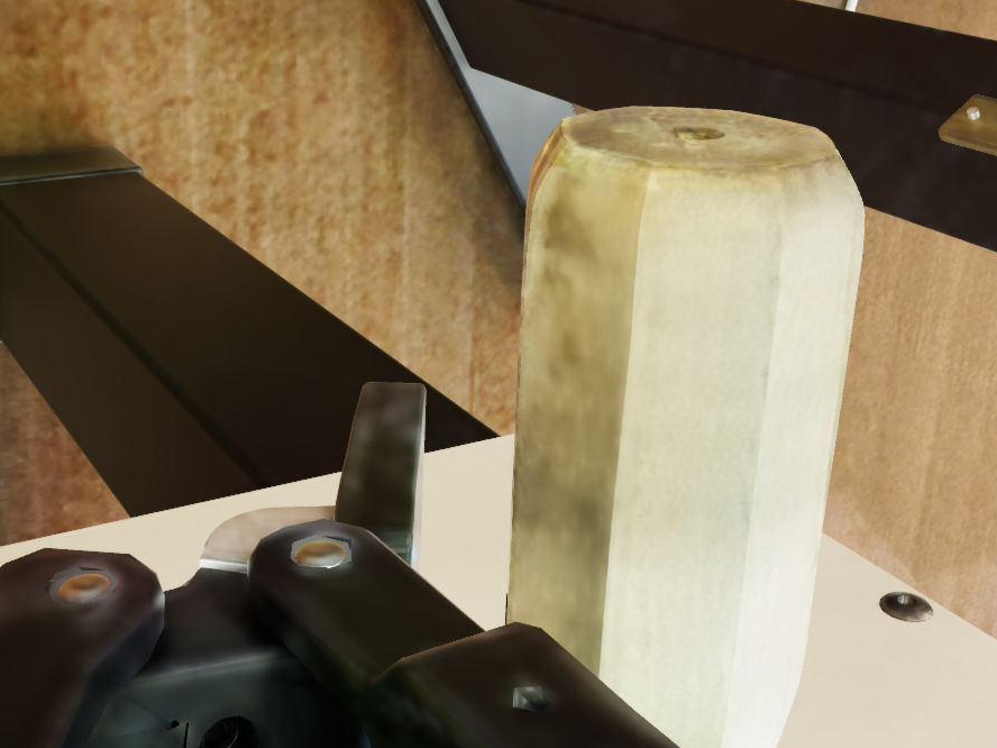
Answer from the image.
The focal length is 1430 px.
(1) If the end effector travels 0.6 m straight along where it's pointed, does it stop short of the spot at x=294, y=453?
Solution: No
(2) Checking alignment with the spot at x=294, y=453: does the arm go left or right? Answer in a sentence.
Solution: I'd say left.
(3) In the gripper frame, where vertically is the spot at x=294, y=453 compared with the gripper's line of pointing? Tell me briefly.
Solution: About 0.159 m down.
